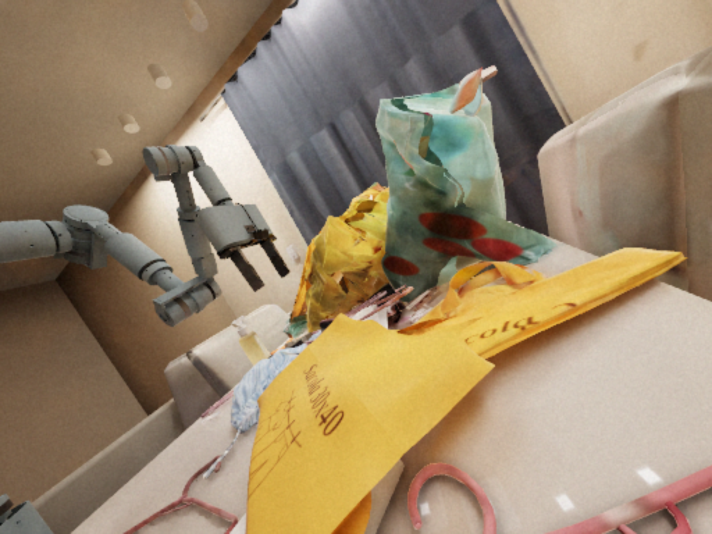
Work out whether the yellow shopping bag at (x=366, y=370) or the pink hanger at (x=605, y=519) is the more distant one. the yellow shopping bag
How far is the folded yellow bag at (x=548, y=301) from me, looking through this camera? 25.5 centimeters
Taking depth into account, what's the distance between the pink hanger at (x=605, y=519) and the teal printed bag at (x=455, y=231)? 40.4 centimeters
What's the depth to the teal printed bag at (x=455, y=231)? 46.1 centimeters
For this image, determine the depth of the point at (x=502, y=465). 15.9 centimeters
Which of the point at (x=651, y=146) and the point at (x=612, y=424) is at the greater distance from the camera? the point at (x=651, y=146)
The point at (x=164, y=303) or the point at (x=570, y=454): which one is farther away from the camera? the point at (x=164, y=303)
